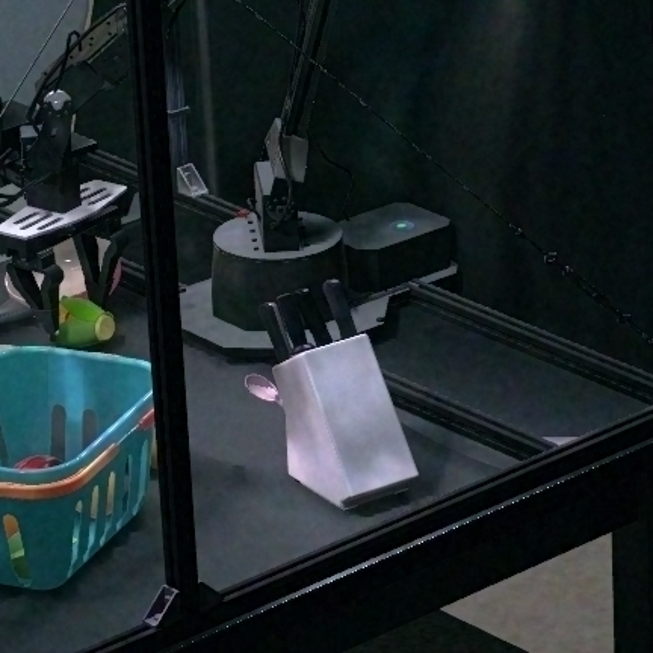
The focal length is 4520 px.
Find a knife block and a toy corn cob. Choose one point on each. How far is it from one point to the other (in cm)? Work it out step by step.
Knife block: at (336, 436), depth ≈ 394.0 cm
Toy corn cob: at (88, 316), depth ≈ 428.5 cm
Difference across the image ≈ 25.9 cm
Depth difference = 428.5 - 394.0 = 34.5 cm
Straight-line distance = √(difference across the image² + depth difference²) = √(25.9² + 34.5²) = 43.1 cm
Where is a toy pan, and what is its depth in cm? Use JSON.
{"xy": [11, 312], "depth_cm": 435.3}
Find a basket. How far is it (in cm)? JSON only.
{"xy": [47, 526], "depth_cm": 379.4}
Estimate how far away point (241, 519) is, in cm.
395.7
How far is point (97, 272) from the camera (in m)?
4.335
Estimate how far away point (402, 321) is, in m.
4.339
